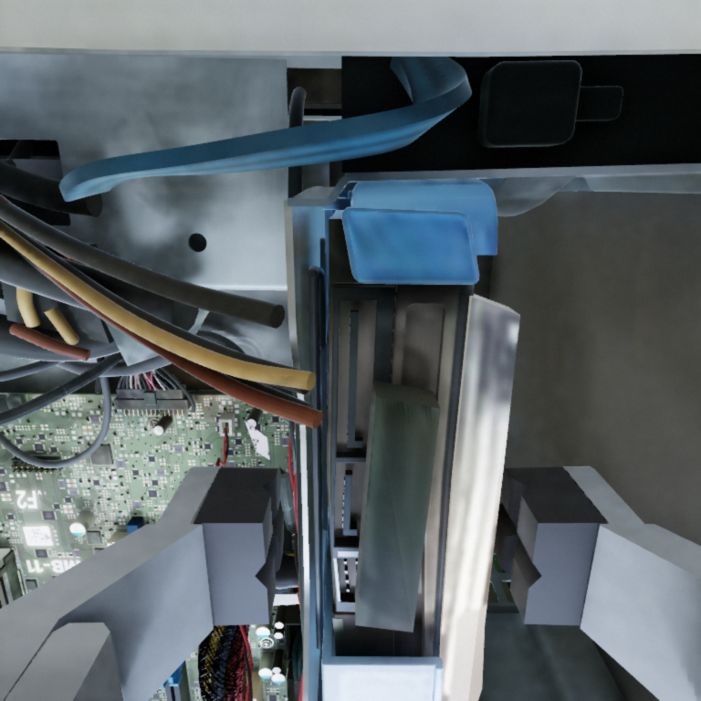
Q: Estimate how far the blue drive caddy at column 405, row 261 lies from pixel column 450, row 128 in the physical scene.
A: 4.2 centimeters
Q: Which of pixel column 636, row 118 or the blue drive caddy at column 405, row 261 is the shorter distance from the camera?
A: The blue drive caddy at column 405, row 261
Q: which one closer to camera, pixel column 298, row 435 or pixel column 376, row 350?
A: Pixel column 376, row 350
